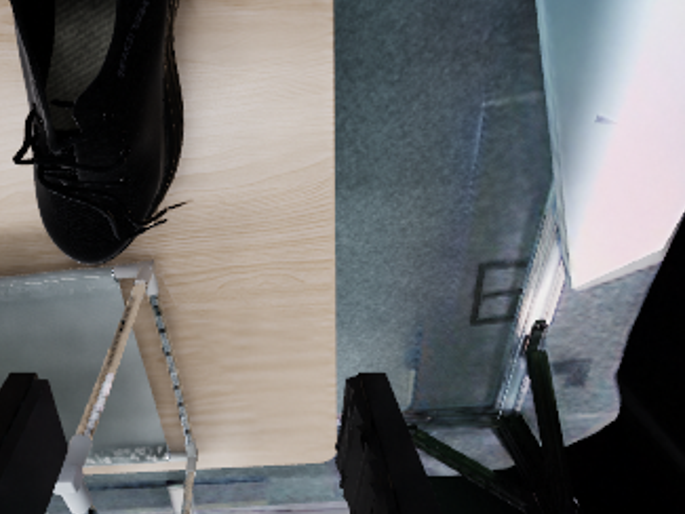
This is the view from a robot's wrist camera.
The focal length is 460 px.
What's the spatial distance between the point at (119, 146) and the black shoe near (104, 26)? Give it in cm. Leave out the unit. Answer: 8.6
Compute the depth of the point at (74, 424) in camera coordinates. Give it in cm. Leave out the unit. Answer: 46.0
Say whether the black shoe near (104, 26) is located less than 19 centimetres from the camera that shot this. Answer: No.
Does the point at (133, 249) fall at a range of less than 20 centimetres from the camera? Answer: No.
